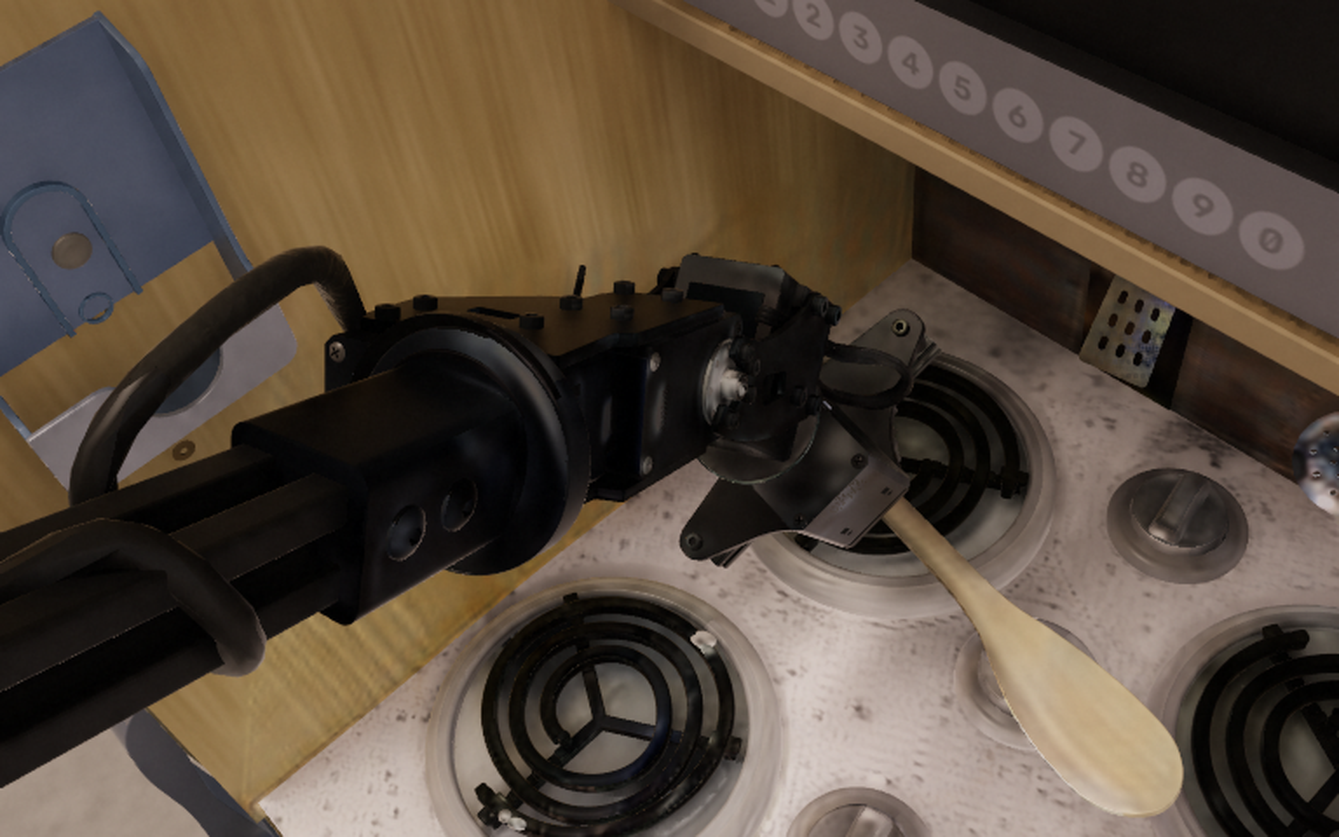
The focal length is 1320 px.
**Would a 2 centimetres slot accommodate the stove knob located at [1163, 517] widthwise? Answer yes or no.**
No.

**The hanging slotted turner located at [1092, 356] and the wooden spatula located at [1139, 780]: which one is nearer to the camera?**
The wooden spatula.

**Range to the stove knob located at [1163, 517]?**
51 centimetres.

